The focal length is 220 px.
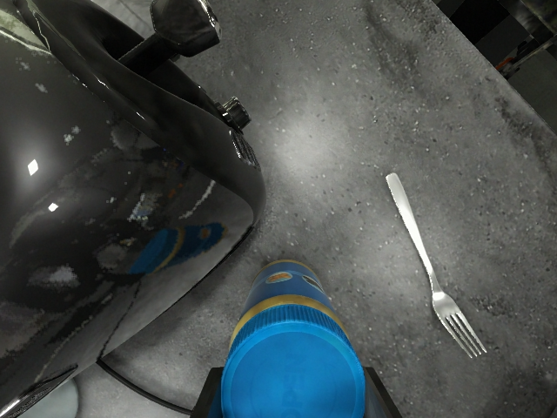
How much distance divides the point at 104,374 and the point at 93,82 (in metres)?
0.307

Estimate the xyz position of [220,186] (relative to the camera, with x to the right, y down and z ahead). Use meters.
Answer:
(-0.027, -0.010, 0.102)

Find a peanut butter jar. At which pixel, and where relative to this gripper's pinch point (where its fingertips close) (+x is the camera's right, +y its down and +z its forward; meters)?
(269,293), offset (-0.013, -0.037, 0.019)

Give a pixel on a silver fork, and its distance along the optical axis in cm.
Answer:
[441,305], 22.3 cm

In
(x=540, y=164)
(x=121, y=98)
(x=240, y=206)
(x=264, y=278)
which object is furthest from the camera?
(x=540, y=164)

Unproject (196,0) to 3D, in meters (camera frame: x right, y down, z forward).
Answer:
(-0.030, -0.076, 0.079)

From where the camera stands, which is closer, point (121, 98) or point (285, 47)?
point (121, 98)

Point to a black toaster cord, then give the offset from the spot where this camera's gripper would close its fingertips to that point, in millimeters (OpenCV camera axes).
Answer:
[115,374], offset (-177, 79, 104)

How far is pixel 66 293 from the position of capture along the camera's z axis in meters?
0.061

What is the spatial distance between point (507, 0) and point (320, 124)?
32.5 centimetres

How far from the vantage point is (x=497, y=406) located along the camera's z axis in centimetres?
22.6

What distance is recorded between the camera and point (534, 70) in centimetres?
116.9

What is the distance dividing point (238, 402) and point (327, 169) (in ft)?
0.649

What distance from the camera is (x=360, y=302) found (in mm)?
229

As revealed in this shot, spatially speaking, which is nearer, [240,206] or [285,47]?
[240,206]

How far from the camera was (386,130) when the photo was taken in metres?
0.229

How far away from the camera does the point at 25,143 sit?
0.051 meters

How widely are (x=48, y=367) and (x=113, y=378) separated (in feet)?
0.736

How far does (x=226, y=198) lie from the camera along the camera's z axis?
0.359 ft

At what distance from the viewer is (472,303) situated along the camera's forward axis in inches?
8.93
